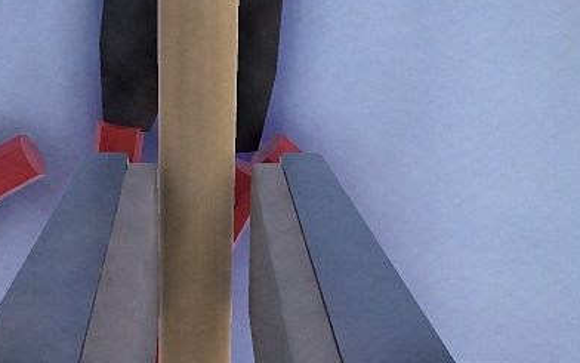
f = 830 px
1. Which is at less depth: the spot at (190, 301) or the spot at (96, 148)?
The spot at (190, 301), it seems.
2. The spot at (293, 185) nearer to the lens than the spot at (64, 360)?
No.
3. Estimate how far from the lens the spot at (190, 12) is.
The spot at (190, 12) sits about 7.8 cm away.
4. Is the camera more than 5 cm away from the spot at (203, 362)?
Yes.
5. how far away is the spot at (267, 261) from the camera in this shot
Looks like 6.8 cm.
6. What is the Euclidean distance between the spot at (190, 12) and the spot at (293, 185)?
About 1.9 cm, straight-line.
